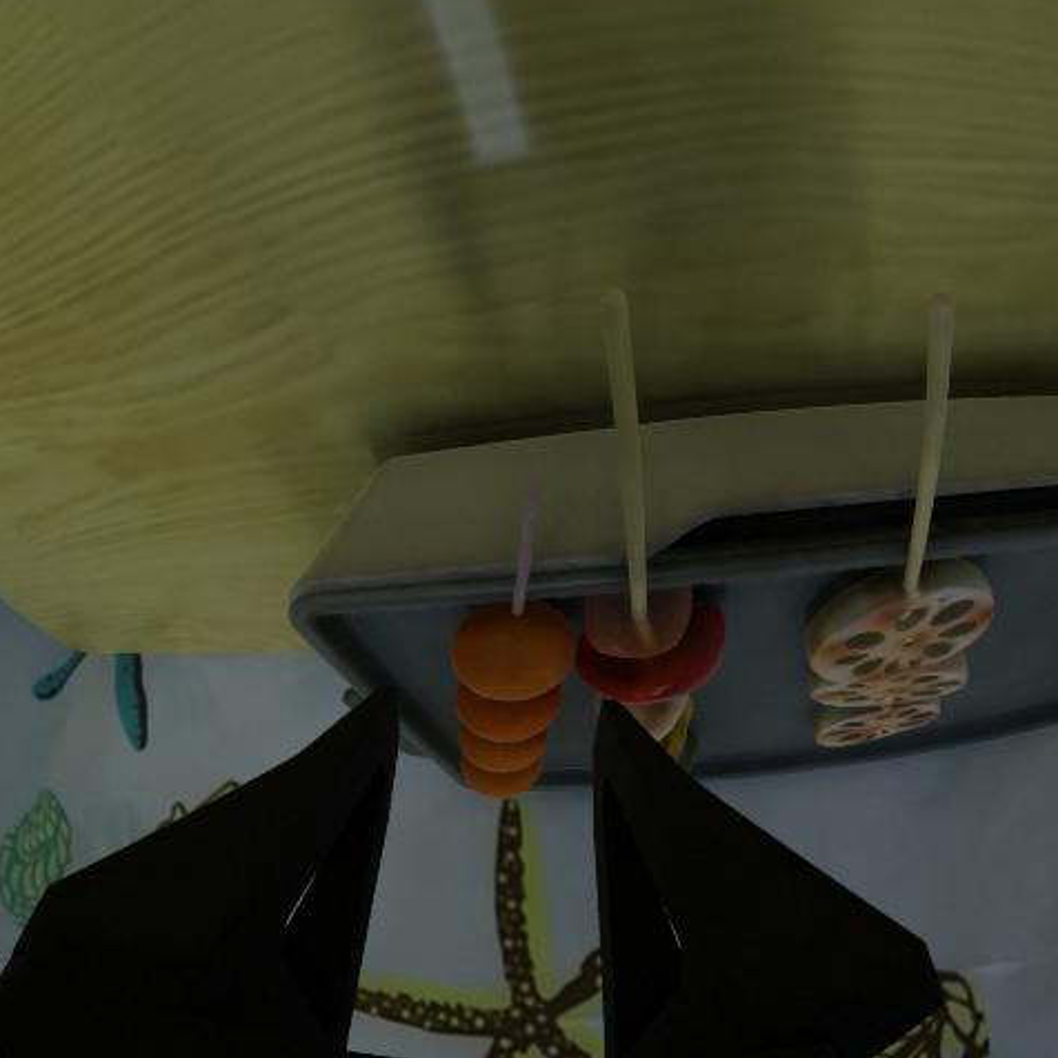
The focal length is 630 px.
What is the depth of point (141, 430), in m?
0.212
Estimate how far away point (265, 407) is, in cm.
20.3
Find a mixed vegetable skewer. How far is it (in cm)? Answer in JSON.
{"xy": [641, 645], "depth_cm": 14.2}
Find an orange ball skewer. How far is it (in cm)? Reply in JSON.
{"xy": [498, 654], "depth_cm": 14.5}
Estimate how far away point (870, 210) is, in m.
0.128
